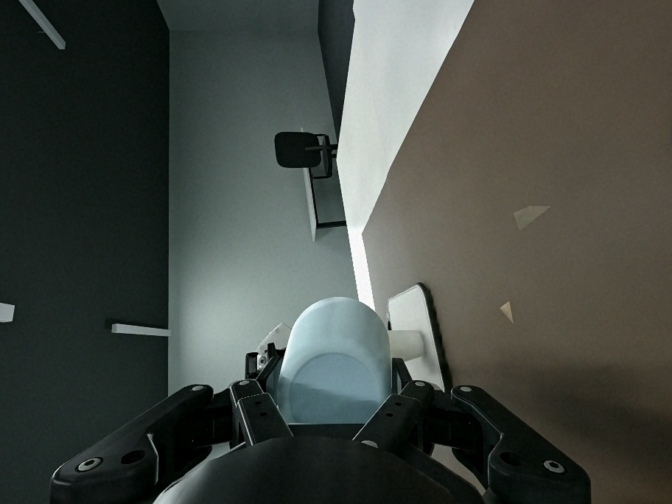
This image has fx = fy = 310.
If I'm looking through this camera, how far away is the spot at pixel column 375, row 107? Answer: 86.1 cm.
camera to the spot at pixel column 643, row 99 distance pls Answer: 22.3 cm.
Distance from the spot at pixel column 575, row 492 to the spot at pixel column 359, row 422? Answer: 9.5 cm.
Please estimate how far the spot at pixel column 256, row 406 lies from the spot at pixel column 446, row 124. Answer: 51.8 cm.
I need to know if the spot at pixel column 359, row 422 is closer than 8.6 cm to the camera. Return a boolean. Answer: False
